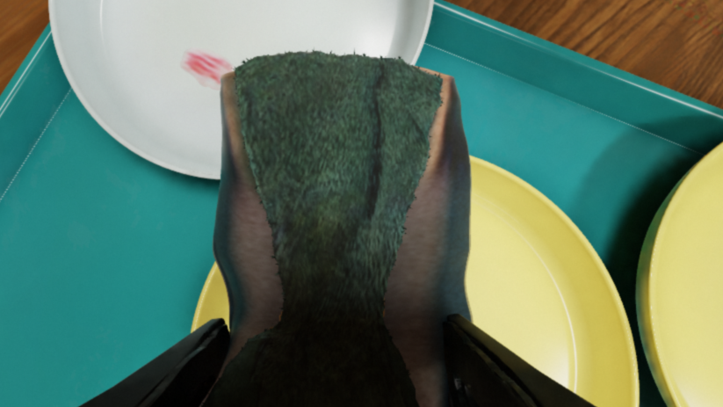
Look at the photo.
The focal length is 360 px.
What distance separates the spot at (425, 177) from the camera?
Answer: Roughly 8.5 cm.
Tell me the distance between the sponge seen at (358, 335) and the spot at (586, 404).
Answer: Roughly 4.1 cm.
Need depth of the sponge seen at (358, 335) from the camera.
Answer: Roughly 7.8 cm.
What is the depth separation between the spot at (317, 367) and the spot at (418, 32), the farther of the two?
Answer: Roughly 9.5 cm.
Which of these is closer to the viewer: the spot at (586, 404) or the spot at (234, 15)?
Answer: The spot at (586, 404).
